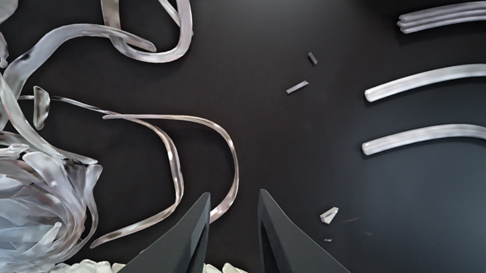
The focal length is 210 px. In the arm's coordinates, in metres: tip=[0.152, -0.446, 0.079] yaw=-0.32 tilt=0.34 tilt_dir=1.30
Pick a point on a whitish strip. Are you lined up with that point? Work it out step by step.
Whitish strip: pixel (219, 213)
Where the gripper would land: (236, 172)
Offset right in the image: about -0.013 m
Offset up in the image: about -0.034 m
Image right, in the arm's axes = (cos(yaw), sin(yaw)) = (cos(-0.32), sin(-0.32)) = (0.949, -0.315)
Image up, in the arm's axes = (-sin(yaw), cos(yaw)) = (0.315, 0.949)
Move = offset right * image right + offset up * image up = -0.013 * (0.949, -0.315) + (-0.034) * (0.315, 0.949) = (-0.023, -0.028) m
Goal = tip + move = (0.152, -0.446) + (-0.023, -0.028) = (0.129, -0.474) m
Length of the move = sqrt((-0.023)^2 + (-0.028)^2) = 0.036 m
Lined up (within 0.02 m)? 0.036 >= 0.02, so no
